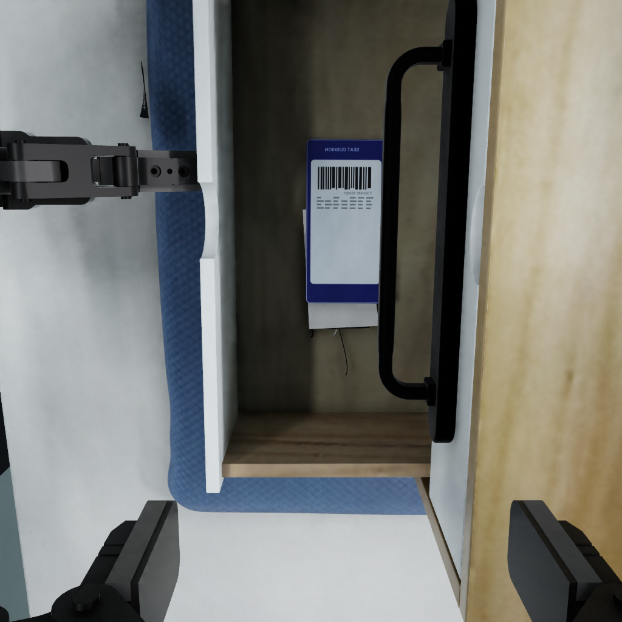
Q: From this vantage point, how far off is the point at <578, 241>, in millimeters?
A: 246 millimeters
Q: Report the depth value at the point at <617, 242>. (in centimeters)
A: 24.6 centimeters
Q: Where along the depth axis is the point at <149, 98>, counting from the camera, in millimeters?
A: 447 millimeters
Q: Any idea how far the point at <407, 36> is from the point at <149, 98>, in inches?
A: 7.1 inches
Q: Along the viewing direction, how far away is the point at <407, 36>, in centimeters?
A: 40.7 centimeters
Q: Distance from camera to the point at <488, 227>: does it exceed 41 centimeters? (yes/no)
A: No
